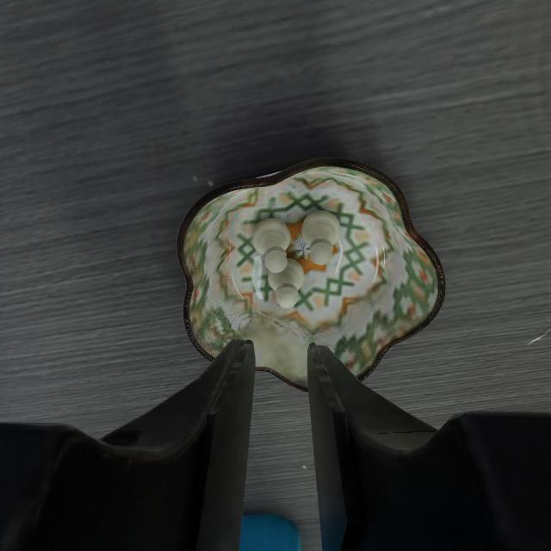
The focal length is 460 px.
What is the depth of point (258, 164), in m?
0.184
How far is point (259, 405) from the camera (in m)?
0.256
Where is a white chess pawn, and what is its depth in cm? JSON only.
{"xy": [273, 235], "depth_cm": 18.1}
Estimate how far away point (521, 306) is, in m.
0.217
